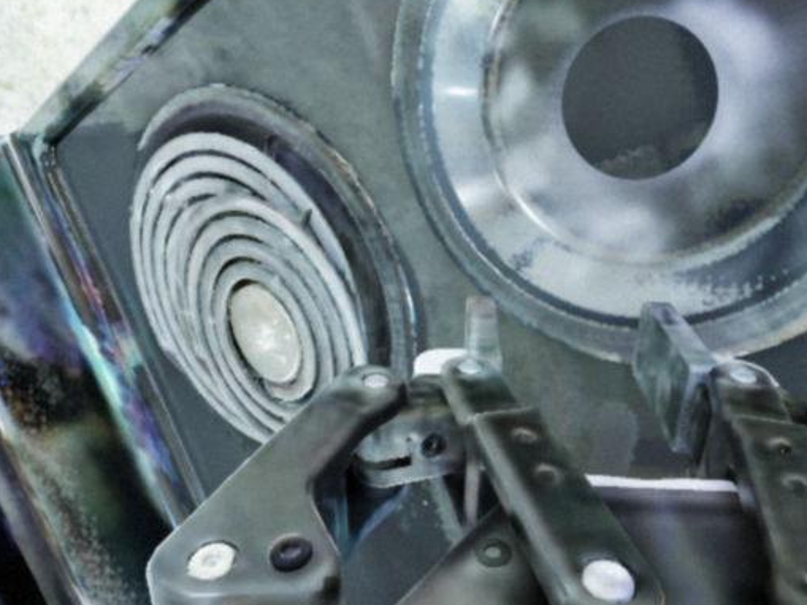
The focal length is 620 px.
### In the wrist camera image, what side-to-side and up-down translation aligns the tool tip with the burner located at (287, 342)?
a: right by 11.3 cm, up by 7.0 cm
b: left by 11.3 cm, up by 7.0 cm
c: left by 11.3 cm, down by 7.0 cm
d: right by 11.3 cm, down by 7.0 cm
c: left by 11.3 cm, down by 7.0 cm

### Tell me whether the hand should shift up or down, as the wrist camera sees it, to point at the point at (56, 453).
a: up
b: down
b: down

### Say how far the tool tip is from the point at (27, 510).
a: 43.6 cm
b: 91.0 cm
c: 20.9 cm
a: 43.6 cm

